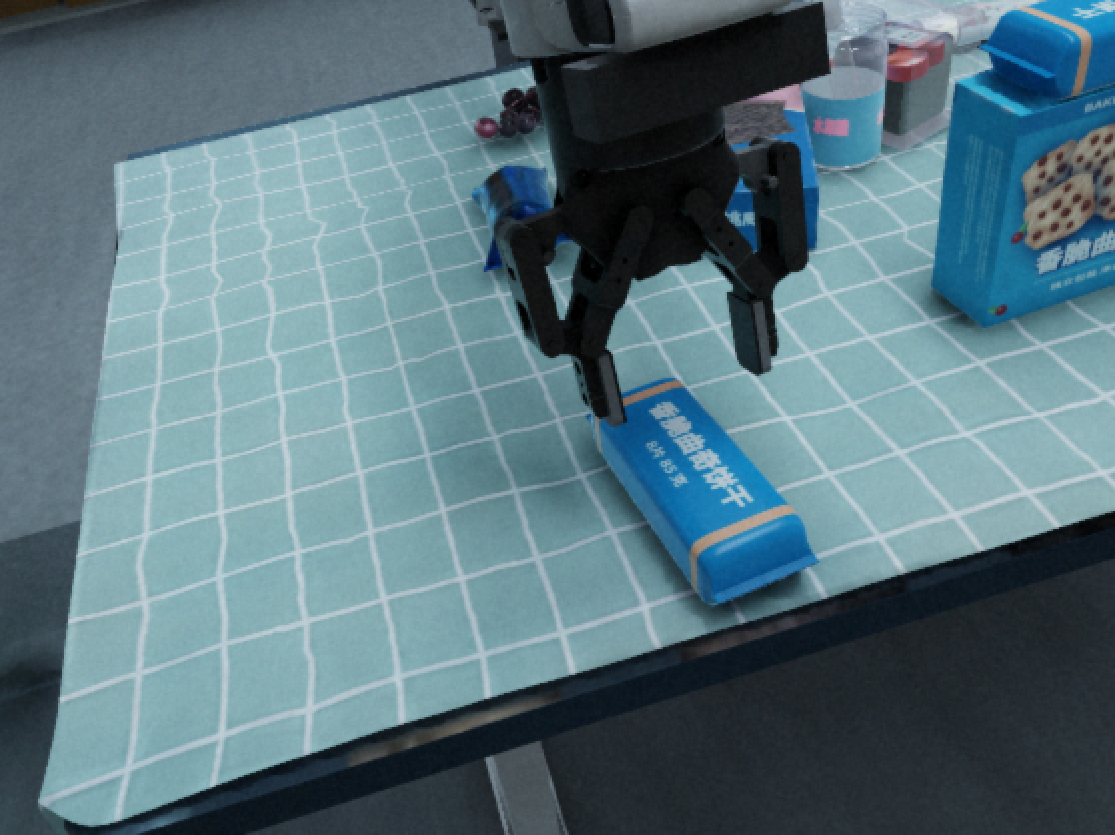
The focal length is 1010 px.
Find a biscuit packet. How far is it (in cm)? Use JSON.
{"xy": [740, 554], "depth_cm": 44.2}
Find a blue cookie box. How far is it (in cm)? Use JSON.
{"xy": [1010, 250], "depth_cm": 55.9}
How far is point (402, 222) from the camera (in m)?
0.794
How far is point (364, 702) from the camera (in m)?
0.443
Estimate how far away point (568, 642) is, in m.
0.455
